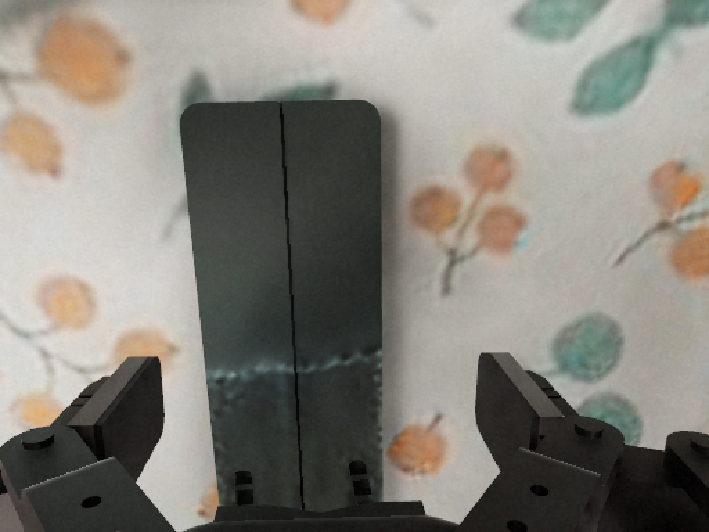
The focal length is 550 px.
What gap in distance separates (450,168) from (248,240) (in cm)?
7.5

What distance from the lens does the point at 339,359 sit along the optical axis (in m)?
0.193

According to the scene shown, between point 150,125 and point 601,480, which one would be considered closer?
point 601,480

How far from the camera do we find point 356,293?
18.6cm

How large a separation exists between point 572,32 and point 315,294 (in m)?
0.125

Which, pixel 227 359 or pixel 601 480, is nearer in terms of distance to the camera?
pixel 601 480

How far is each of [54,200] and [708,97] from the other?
0.231 metres

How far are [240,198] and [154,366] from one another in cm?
6.2

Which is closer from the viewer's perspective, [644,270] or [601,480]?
[601,480]

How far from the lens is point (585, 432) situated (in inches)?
3.87

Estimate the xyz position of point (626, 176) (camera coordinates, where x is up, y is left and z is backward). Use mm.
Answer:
(33, -100, -202)

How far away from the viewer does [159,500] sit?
21.8cm

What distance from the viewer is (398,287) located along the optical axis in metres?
0.204

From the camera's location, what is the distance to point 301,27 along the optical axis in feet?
0.576

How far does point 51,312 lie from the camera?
7.58 inches

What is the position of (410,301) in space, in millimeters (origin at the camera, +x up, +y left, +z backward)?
(-13, -21, -206)

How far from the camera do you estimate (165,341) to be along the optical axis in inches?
7.87
